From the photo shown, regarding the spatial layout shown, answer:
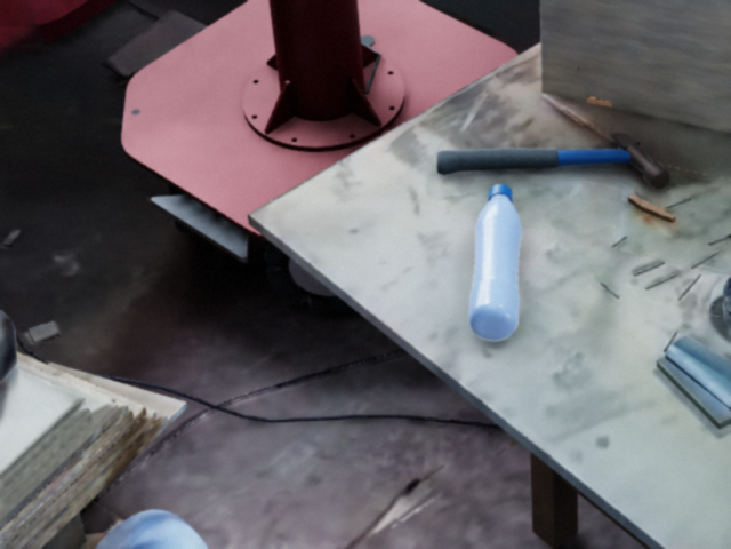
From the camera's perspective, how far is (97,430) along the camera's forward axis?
2736 mm

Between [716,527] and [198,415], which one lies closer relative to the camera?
[716,527]

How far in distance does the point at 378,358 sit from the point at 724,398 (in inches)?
36.00

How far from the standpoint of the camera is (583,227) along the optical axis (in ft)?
8.446

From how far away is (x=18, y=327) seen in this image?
3.273 metres

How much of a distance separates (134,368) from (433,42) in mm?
698

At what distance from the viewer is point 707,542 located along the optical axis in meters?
2.203

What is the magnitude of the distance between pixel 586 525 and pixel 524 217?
528mm

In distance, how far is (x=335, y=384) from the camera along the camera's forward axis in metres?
3.134

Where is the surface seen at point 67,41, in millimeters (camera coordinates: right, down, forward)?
(-539, -421, 3812)

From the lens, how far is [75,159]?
140.33 inches

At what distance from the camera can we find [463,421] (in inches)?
120.11

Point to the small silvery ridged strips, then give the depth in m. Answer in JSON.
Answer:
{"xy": [703, 380], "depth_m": 2.355}

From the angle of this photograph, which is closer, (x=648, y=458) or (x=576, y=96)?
(x=648, y=458)

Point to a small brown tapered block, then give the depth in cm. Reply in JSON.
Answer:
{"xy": [648, 208], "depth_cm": 257.7}

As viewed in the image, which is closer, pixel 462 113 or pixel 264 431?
pixel 462 113

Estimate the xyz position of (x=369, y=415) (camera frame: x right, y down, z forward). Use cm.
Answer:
(0.6, 20.6, 307.0)

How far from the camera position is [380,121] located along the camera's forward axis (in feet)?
10.390

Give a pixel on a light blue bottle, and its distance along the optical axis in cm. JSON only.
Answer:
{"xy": [495, 325], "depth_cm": 241.6}

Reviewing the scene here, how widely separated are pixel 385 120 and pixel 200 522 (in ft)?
2.209
